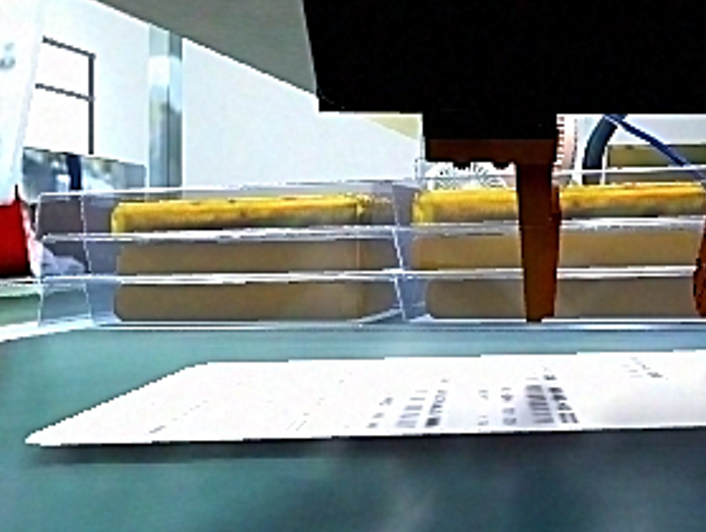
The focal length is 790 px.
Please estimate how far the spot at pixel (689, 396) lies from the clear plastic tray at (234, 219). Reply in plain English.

Roughly 259 millimeters in a straight line.

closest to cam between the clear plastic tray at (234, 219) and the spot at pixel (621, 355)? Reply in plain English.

The spot at pixel (621, 355) is closer to the camera.

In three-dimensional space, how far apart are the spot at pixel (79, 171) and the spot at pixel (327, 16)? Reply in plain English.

Approximately 1520 millimeters.

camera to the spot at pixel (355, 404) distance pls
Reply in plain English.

It's roughly 181 millimeters from the lens.

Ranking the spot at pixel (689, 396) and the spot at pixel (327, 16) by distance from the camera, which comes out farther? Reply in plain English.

The spot at pixel (689, 396) sits farther back.

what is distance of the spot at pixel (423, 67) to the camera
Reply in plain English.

Approximately 140 millimeters.

